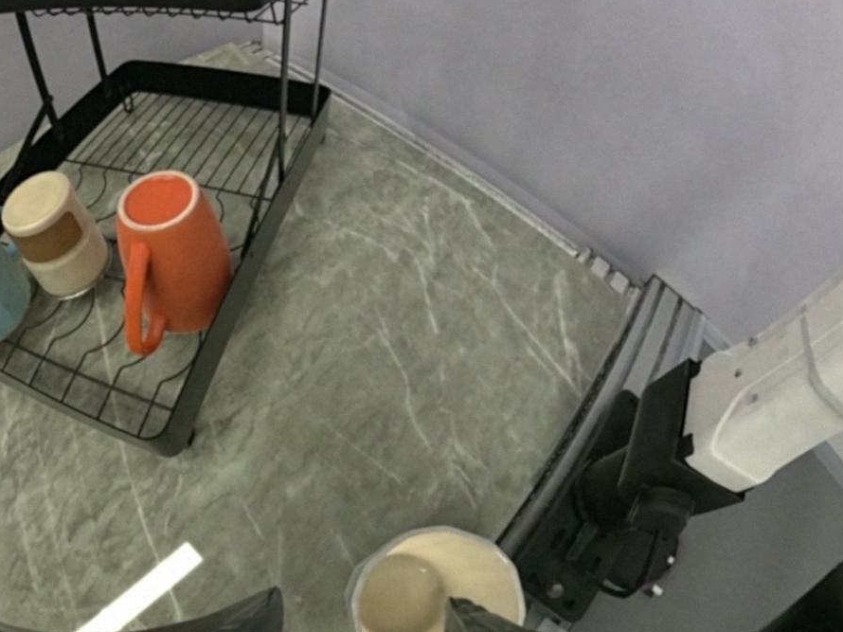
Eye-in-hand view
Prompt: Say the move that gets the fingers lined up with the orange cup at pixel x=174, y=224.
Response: Left 115 millimetres, up 74 millimetres

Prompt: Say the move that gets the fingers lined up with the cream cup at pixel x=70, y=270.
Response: Left 236 millimetres, up 37 millimetres

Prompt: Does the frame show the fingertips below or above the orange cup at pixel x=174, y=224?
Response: Below

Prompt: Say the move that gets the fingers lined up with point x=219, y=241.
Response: Left 100 millimetres, up 58 millimetres

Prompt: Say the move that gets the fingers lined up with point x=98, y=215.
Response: Left 282 millimetres, up 71 millimetres

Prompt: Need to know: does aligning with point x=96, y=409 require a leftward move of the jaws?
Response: Yep

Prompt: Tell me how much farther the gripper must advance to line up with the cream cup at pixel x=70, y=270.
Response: 221 millimetres

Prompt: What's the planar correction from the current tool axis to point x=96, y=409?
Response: Left 213 millimetres, down 69 millimetres

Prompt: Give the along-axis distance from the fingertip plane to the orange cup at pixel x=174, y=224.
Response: 176 millimetres

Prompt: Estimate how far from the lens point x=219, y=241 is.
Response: 295 millimetres

